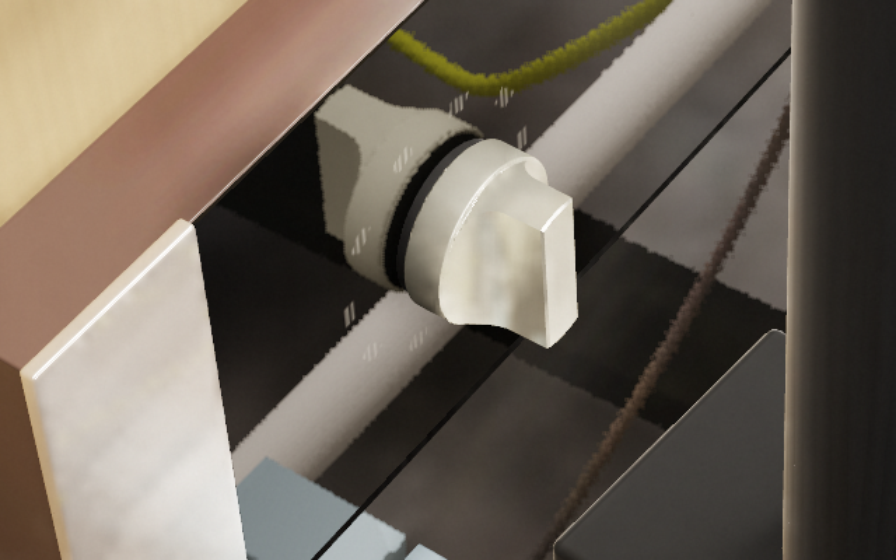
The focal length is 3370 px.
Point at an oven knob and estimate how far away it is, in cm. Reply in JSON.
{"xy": [486, 213], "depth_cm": 66.4}
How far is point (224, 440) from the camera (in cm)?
64.8
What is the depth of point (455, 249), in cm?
66.7
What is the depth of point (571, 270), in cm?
67.7
